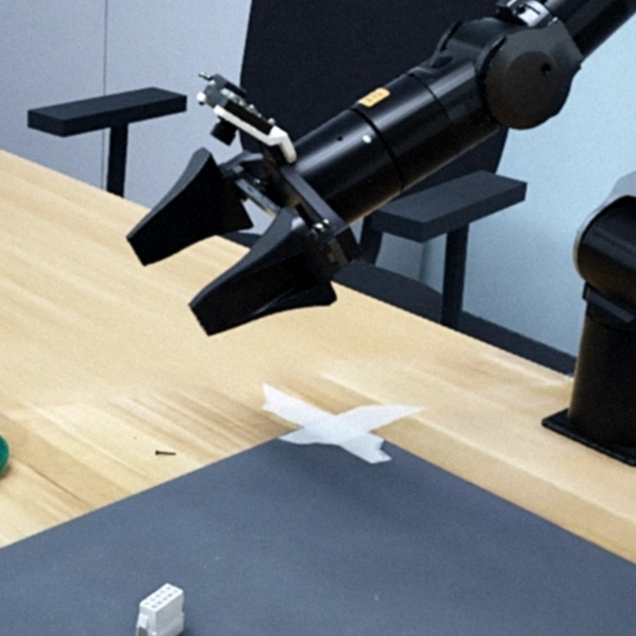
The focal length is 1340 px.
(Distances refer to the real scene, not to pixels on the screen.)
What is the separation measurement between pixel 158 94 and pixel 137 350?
1098 mm

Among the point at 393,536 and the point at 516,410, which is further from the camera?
the point at 516,410

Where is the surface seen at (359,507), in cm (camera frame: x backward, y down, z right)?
(-81.3, 11.4, 2.5)

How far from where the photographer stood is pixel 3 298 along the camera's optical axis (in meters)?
1.08

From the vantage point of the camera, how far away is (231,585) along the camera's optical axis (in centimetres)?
72.3

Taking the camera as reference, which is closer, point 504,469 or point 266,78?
point 504,469

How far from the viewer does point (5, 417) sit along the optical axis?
2.905 feet

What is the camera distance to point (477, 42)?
0.77m

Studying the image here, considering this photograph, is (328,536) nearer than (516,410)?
Yes

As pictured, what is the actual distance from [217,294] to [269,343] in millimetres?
340

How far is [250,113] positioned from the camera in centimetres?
71.7

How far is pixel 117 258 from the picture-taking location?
3.896 ft

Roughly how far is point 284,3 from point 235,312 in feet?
4.60

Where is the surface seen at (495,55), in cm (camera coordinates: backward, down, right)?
(-75.2, -14.6, 9.9)

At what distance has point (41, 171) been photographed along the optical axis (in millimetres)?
1417

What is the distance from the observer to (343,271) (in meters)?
2.01

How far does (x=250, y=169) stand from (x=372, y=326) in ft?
1.03
